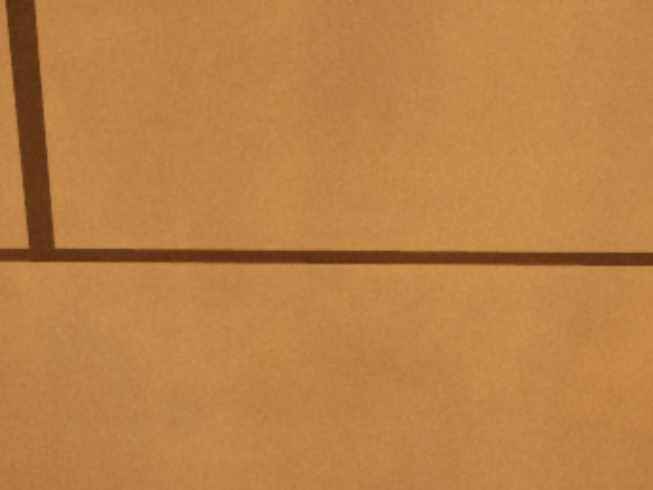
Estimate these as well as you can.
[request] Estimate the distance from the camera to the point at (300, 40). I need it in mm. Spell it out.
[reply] one hundred twenty-five millimetres
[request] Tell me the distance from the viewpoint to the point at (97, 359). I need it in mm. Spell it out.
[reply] one hundred forty-eight millimetres
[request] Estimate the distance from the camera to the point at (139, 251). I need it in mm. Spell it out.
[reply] one hundred thirty-nine millimetres
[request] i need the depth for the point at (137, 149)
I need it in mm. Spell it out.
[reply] one hundred thirty-two millimetres
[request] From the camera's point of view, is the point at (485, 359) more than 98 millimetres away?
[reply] yes
